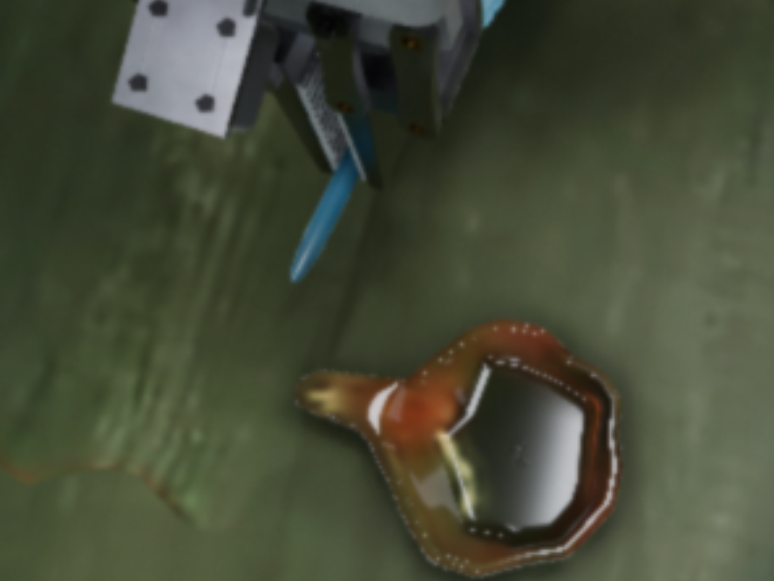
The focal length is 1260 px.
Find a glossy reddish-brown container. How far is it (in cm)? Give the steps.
Position in the image: (500, 399)
Endpoints: (443, 348), (506, 570)
Size in pixels = sqrt((506 - 443)^2 + (570 - 348)^2) = 231 px
Actual size ≈ 7.0 cm
Distance = focal length * actual size / size in pixels = 1260 * 7.0 / 231 = 38.2 cm
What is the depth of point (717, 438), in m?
0.395
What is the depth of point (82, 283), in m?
0.446
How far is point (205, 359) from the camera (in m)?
0.430
